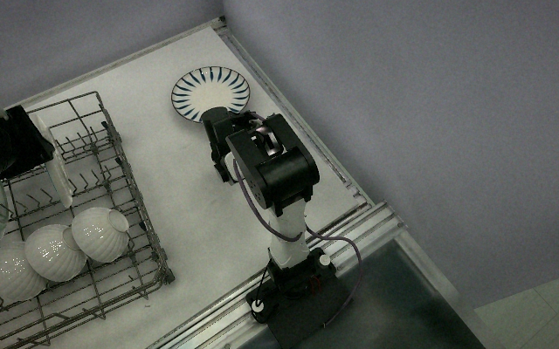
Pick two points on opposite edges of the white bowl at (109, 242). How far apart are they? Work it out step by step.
True size ≈ 10.8 cm
Edges: (100, 207), (100, 261)
Size in the image = 261 - 207 = 54 px
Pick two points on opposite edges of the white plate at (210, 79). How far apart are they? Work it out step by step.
True size ≈ 20.5 cm
Edges: (172, 104), (248, 82)
Size in the image = √((248 - 172)² + (104 - 82)²) = 79 px
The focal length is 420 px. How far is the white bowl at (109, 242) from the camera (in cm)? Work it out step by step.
Depth = focal length × true size / size in the image = 420 × 10.8 / 54 = 84.0 cm
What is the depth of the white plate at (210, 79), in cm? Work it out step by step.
Depth = focal length × true size / size in the image = 420 × 20.5 / 79 = 109.0 cm
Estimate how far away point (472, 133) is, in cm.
67.6
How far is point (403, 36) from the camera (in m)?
0.70
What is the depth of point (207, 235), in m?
0.96
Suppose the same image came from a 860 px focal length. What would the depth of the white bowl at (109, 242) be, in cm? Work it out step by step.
Depth = focal length × true size / size in the image = 860 × 10.8 / 54 = 172.0 cm
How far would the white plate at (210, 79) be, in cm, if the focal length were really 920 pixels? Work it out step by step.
Depth = focal length × true size / size in the image = 920 × 20.5 / 79 = 238.7 cm
